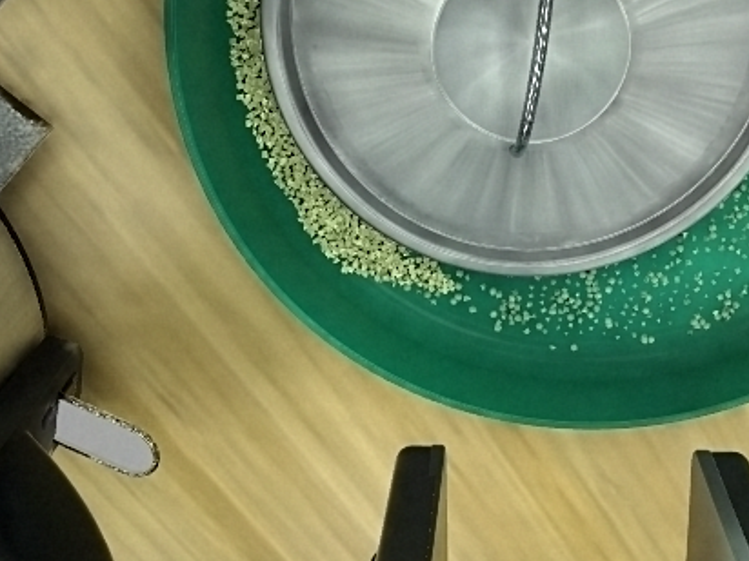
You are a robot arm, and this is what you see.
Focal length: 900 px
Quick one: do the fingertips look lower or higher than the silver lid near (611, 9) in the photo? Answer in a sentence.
The fingertips are lower in the photo.

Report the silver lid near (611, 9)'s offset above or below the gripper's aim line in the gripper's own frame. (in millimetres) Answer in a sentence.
The up/down move of the end effector in its own frame that lines it up with the silver lid near (611, 9) is 63 millimetres up.

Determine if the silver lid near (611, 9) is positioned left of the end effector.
No

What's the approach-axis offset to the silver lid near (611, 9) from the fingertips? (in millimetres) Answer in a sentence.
Along the gripper's pointing direction, the silver lid near (611, 9) lies ahead of the fingertips by 89 millimetres.

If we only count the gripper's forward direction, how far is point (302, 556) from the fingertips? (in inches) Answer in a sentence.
Looking down the gripper's axis, the fingertips are behind point (302, 556) by 5.3 inches.

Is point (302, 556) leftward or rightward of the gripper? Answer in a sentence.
In the photo, point (302, 556) is found to the left of the gripper.

